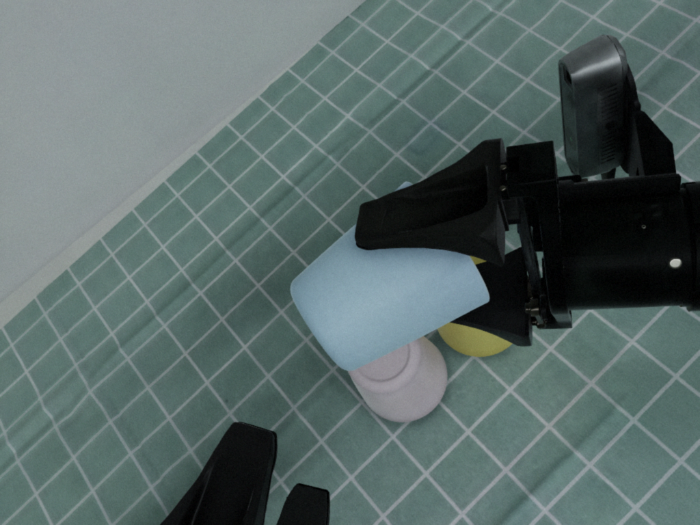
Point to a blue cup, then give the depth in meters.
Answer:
[339, 288], 0.284 meters

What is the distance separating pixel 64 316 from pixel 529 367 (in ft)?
1.538

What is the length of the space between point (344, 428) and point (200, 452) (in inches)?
5.24

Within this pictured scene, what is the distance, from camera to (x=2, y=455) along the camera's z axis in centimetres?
58.0

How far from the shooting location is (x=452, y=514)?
1.489 feet

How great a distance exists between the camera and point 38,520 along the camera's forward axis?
545mm

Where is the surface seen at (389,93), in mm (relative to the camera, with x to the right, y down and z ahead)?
(41, -176, 621)

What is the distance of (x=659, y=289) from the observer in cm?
25.3

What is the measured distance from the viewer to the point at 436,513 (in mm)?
457

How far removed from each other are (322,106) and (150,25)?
7.38 inches

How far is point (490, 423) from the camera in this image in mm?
472

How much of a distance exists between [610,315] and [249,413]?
316mm

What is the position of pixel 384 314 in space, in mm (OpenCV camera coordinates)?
(16, 25, 282)

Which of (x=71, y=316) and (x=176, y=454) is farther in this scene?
(x=71, y=316)

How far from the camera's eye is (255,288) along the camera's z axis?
0.577 metres

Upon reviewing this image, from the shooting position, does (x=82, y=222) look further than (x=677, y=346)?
Yes

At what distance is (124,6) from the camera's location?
0.518 meters

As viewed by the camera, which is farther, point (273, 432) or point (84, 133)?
point (84, 133)
